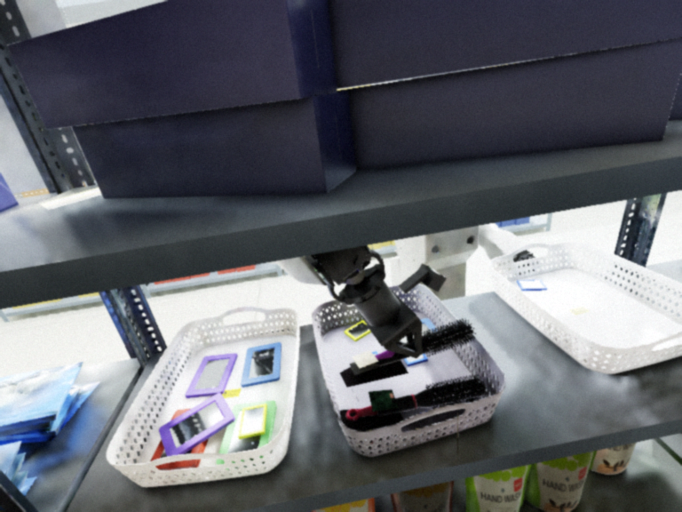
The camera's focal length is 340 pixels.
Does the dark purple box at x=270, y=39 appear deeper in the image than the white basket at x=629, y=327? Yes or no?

No.

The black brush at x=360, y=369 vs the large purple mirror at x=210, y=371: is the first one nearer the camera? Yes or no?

Yes.

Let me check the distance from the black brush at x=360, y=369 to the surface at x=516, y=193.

13.8 in.

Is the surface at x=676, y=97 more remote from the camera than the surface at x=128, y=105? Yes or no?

Yes.

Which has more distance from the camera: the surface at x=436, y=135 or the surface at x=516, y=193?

The surface at x=436, y=135.

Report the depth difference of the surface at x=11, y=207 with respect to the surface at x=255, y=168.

5.6 in.

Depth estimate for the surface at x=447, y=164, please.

15.3 in.

